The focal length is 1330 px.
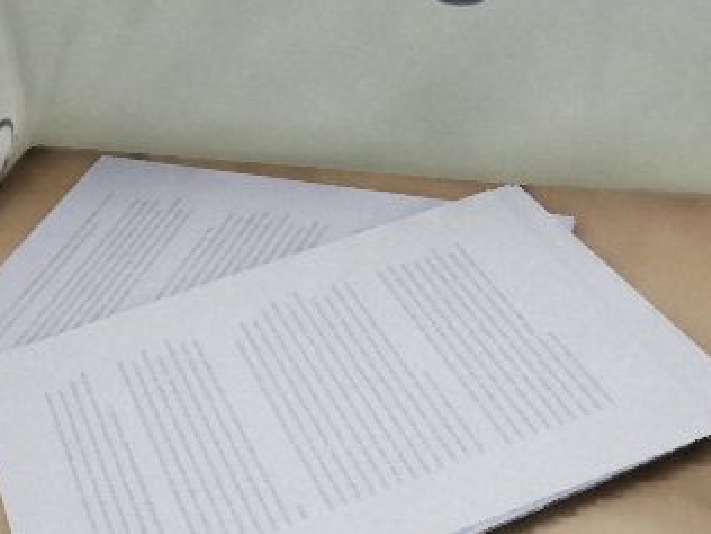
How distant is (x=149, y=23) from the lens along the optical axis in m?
0.77

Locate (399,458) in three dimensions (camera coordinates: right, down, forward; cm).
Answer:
(1.9, 8.3, 58.2)

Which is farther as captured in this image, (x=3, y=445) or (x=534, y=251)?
(x=534, y=251)

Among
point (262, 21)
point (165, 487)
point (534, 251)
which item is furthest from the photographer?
point (262, 21)

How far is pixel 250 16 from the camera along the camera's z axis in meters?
0.75

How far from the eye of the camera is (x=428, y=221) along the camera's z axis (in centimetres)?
71.9

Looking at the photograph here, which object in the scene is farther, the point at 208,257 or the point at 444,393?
the point at 208,257

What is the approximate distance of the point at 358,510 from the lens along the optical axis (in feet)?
1.84

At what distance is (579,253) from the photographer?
689 millimetres

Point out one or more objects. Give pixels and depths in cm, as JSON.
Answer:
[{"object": "white printed document", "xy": [500, 379], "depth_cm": 61.6}]

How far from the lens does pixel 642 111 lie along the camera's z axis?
2.344 ft

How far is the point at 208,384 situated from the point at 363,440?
86 millimetres

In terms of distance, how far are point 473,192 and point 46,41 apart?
26.5 centimetres

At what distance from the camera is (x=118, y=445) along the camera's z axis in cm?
60.5

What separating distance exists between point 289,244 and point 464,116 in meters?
0.12

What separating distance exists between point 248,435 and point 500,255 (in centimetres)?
17.2

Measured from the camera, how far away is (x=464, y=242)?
0.70 meters

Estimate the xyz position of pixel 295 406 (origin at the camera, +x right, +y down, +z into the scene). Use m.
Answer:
(-0.028, 0.065, 0.614)
